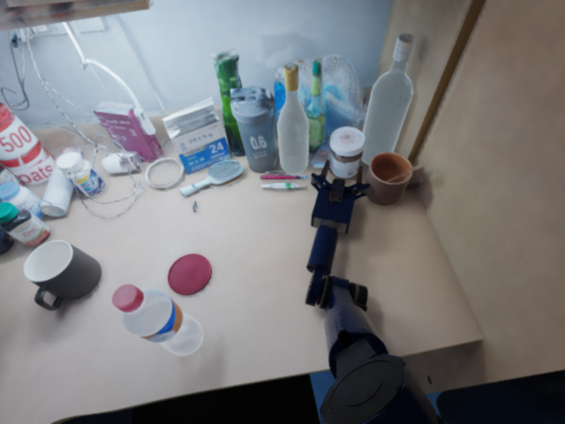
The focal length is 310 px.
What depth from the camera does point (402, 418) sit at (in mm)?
192

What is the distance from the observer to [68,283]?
0.61m

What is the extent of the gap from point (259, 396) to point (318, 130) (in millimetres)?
728

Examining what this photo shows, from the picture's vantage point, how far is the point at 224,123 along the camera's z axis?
77.6cm

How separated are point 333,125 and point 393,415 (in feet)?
2.40

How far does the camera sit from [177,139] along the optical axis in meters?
0.73

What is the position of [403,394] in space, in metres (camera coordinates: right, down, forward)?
(0.077, 0.116, 0.197)

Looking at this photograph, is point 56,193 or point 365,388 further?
point 56,193

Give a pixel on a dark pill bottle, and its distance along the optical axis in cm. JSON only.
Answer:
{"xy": [20, 228], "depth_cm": 68.0}

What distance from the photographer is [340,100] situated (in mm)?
761

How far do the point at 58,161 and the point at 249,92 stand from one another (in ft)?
1.52

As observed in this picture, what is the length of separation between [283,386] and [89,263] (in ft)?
1.93

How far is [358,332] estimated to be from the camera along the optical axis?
1.007ft

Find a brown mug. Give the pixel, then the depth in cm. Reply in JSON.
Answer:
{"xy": [381, 197], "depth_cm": 71.1}

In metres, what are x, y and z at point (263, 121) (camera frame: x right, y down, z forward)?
(-0.040, -0.195, 0.671)

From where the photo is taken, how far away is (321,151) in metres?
0.81

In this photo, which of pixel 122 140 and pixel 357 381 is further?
pixel 122 140

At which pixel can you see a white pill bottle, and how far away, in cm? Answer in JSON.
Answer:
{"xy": [95, 184], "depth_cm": 78.4}

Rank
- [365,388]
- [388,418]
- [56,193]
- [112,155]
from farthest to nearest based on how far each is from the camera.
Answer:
[112,155] > [56,193] > [365,388] > [388,418]

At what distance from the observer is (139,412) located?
2.805 feet

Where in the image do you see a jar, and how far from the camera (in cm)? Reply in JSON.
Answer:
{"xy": [337, 165], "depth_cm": 75.3}
